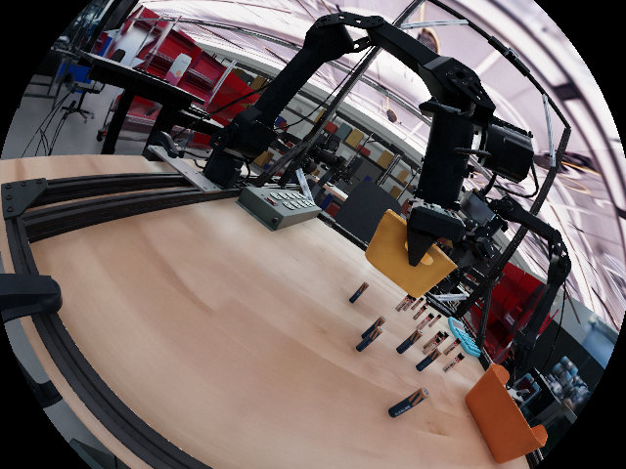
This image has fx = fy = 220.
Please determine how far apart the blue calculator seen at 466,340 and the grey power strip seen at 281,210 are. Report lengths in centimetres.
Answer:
63.9 cm
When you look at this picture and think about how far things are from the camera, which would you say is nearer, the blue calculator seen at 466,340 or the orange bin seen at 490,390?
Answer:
the orange bin
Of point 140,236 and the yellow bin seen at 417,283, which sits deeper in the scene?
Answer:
the yellow bin seen at 417,283
